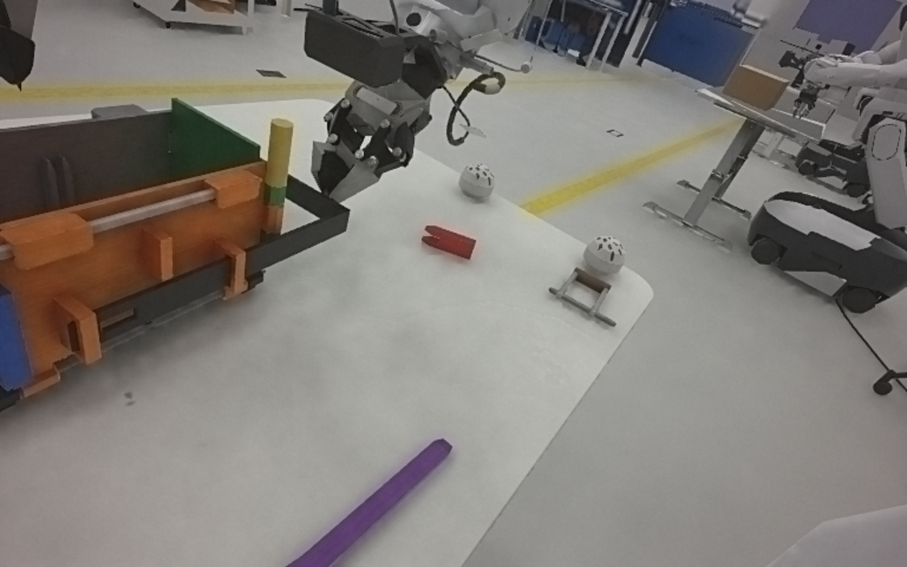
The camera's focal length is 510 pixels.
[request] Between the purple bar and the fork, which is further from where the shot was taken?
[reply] The fork.
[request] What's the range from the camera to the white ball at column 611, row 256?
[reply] 23.0 in.
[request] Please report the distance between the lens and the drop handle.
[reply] 22.2 in.
